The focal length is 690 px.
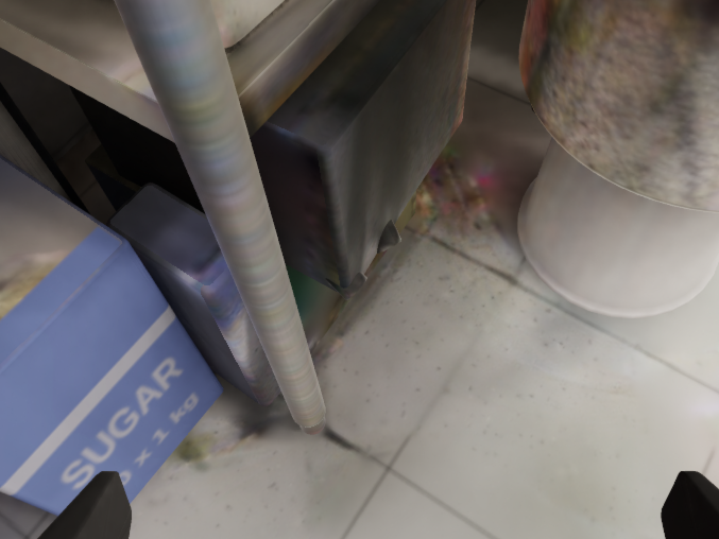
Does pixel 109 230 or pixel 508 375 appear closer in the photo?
pixel 109 230

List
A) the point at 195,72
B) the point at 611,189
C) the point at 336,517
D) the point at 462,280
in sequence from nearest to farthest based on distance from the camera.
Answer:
1. the point at 195,72
2. the point at 611,189
3. the point at 336,517
4. the point at 462,280

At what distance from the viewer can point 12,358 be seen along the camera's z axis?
20.35 inches

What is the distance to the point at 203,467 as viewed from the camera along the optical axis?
2.692 feet

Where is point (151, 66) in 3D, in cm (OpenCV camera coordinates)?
(-9.6, -9.4, 31.6)

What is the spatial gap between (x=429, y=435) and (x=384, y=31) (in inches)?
19.11

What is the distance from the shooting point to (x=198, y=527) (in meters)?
0.786

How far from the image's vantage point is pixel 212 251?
61.8cm

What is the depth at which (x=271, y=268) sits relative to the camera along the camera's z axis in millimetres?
485

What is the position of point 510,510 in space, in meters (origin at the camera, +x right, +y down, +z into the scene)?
(0.172, 0.275, 0.779)

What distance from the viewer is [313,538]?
2.540 feet

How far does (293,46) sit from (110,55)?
107 millimetres

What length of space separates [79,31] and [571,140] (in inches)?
16.72

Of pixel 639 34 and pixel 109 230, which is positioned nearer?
pixel 639 34

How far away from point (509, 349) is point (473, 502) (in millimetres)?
198

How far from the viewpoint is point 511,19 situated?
1180mm

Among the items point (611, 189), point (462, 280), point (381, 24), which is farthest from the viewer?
point (462, 280)

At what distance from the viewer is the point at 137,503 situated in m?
0.803

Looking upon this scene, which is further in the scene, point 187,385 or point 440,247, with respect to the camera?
point 440,247

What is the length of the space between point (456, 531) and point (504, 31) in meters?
0.814

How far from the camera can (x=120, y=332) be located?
2.019 feet

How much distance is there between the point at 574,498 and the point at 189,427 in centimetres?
46.0

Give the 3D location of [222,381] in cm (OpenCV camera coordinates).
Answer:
(-17.5, 14.3, 87.5)
